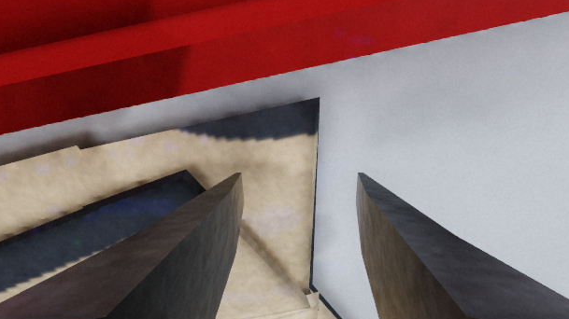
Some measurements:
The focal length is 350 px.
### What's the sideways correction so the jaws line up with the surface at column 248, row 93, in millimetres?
I'd say 15 millimetres left.

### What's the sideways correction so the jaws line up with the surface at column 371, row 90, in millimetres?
I'd say 21 millimetres right.

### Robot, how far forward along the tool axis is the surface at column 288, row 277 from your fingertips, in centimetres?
1.0 centimetres forward.

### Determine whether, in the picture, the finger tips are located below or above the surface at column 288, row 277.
The finger tips appear above the surface at column 288, row 277 in the picture.

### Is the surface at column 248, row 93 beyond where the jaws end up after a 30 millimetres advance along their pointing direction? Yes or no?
No

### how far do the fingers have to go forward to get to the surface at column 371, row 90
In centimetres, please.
That'd be 1.8 centimetres.

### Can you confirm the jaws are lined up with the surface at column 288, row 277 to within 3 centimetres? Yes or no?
No

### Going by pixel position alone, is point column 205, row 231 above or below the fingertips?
In the photo, point column 205, row 231 is below the fingertips.

